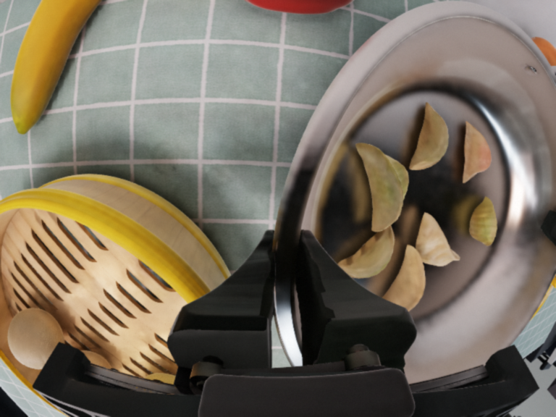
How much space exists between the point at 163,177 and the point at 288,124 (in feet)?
0.287

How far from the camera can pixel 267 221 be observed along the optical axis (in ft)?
0.592

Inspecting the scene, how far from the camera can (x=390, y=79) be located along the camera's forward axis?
146 mm

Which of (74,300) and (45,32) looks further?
(74,300)

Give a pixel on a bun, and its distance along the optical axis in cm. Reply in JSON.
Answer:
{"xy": [32, 344], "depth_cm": 11.0}

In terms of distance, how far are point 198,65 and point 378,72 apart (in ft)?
0.354

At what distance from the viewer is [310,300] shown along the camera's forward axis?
0.081 metres

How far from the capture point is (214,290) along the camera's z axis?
0.069 meters

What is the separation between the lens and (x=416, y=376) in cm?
17.4

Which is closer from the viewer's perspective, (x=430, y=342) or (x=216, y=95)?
(x=216, y=95)

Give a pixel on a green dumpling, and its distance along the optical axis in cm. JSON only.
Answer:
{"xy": [389, 173], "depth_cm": 14.5}

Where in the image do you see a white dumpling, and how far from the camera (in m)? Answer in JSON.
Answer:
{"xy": [434, 237], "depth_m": 0.169}

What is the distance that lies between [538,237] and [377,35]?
255mm

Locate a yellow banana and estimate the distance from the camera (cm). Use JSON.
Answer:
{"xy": [50, 20], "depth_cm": 8.9}

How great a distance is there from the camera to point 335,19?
5.83 inches

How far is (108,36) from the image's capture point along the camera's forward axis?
0.421 ft

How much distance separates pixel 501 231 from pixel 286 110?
241mm

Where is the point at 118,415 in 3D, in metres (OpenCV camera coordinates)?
(-0.031, 0.041, 0.035)

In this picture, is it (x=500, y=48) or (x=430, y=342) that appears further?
(x=430, y=342)

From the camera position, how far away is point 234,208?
175 millimetres

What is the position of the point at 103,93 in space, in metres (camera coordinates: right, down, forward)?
(-0.115, -0.076, 0.139)
